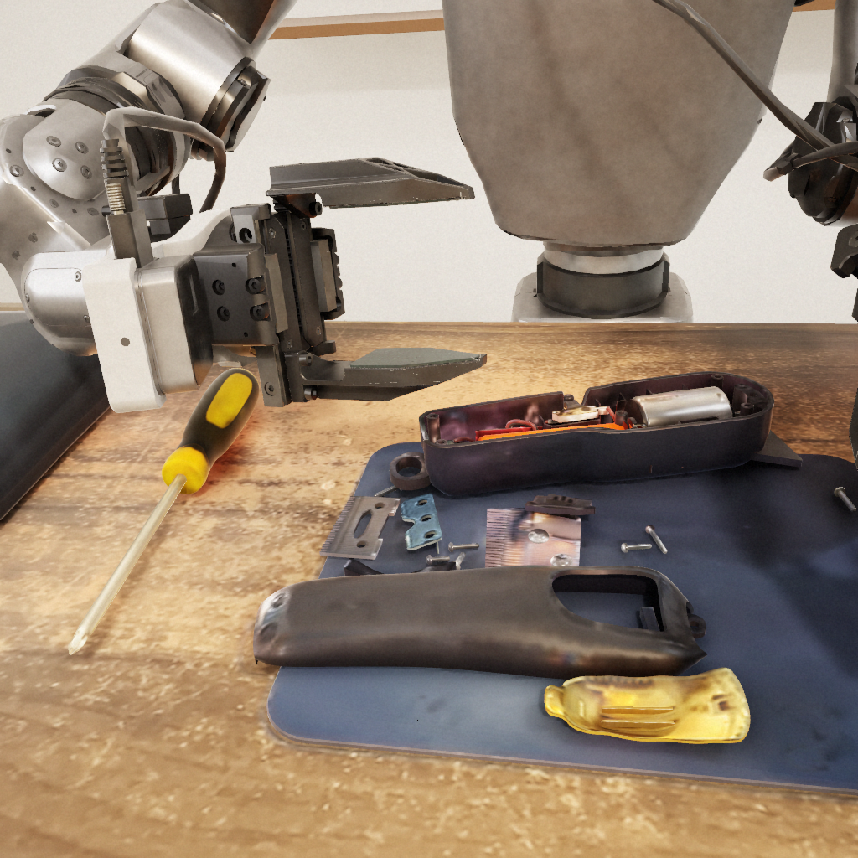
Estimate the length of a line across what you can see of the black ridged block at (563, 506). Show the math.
Real size ~ 2.9 cm
Edges: (527, 501), (595, 511)
Apparent size = sqrt((595 - 527)**2 + (511 - 501)**2) = 69 px
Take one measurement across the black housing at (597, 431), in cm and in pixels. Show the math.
Real size ~ 14.8 cm
Edges: (422, 446), (772, 417)
Apparent size = sqrt((772 - 422)**2 + (446 - 417)**2) = 351 px
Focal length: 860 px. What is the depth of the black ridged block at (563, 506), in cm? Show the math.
Depth = focal length * real size / apparent size = 860 * 2.9 / 69 = 36.1 cm
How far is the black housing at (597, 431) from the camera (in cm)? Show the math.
Depth = focal length * real size / apparent size = 860 * 14.8 / 351 = 36.3 cm
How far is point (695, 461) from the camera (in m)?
0.368
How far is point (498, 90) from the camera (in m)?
0.504
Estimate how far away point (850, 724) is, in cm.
25.8
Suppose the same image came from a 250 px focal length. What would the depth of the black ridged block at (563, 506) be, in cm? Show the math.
Depth = focal length * real size / apparent size = 250 * 2.9 / 69 = 10.5 cm
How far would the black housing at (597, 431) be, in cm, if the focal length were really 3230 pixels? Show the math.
Depth = focal length * real size / apparent size = 3230 * 14.8 / 351 = 136.2 cm
